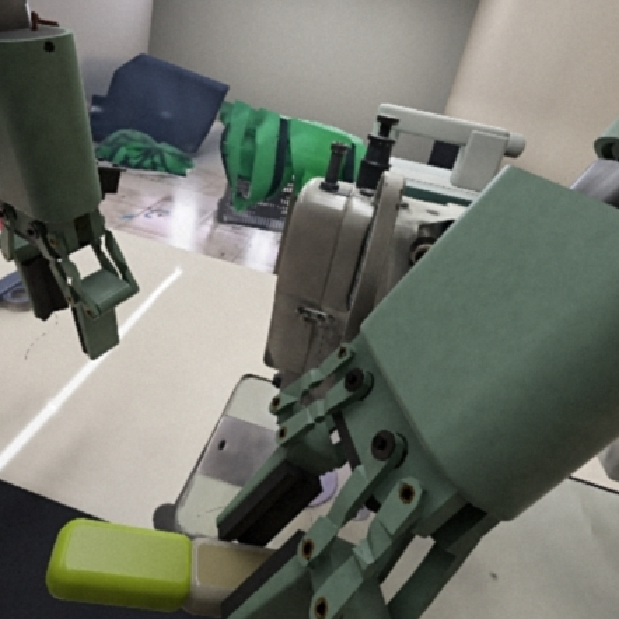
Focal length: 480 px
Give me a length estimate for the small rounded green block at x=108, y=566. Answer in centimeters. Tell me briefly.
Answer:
Probably 5.6 cm.
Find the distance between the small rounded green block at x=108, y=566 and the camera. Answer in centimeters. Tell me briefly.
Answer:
Approximately 19.0 cm.
